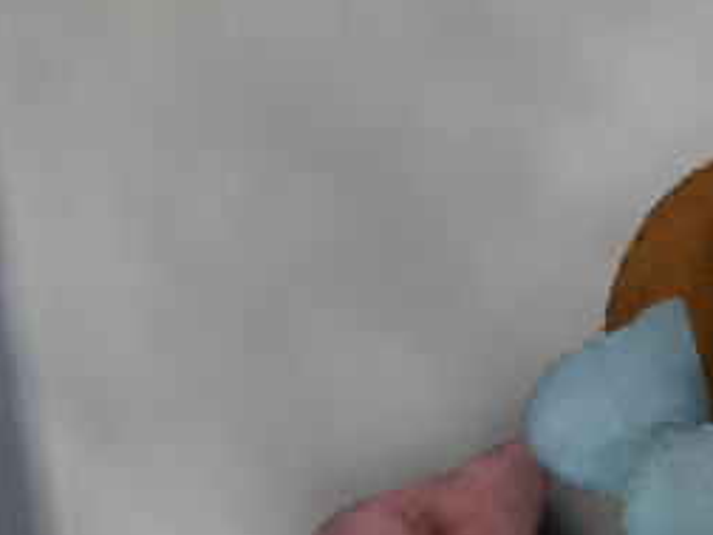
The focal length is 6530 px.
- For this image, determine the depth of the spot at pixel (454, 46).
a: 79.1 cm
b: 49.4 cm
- b
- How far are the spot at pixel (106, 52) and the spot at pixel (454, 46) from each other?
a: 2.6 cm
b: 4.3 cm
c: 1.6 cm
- a
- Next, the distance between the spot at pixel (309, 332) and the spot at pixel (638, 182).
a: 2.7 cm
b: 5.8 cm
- a
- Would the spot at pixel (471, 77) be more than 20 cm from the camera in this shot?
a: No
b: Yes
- b
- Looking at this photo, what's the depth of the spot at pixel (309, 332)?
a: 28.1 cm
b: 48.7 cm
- b
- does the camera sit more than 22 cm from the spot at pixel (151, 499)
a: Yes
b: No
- a
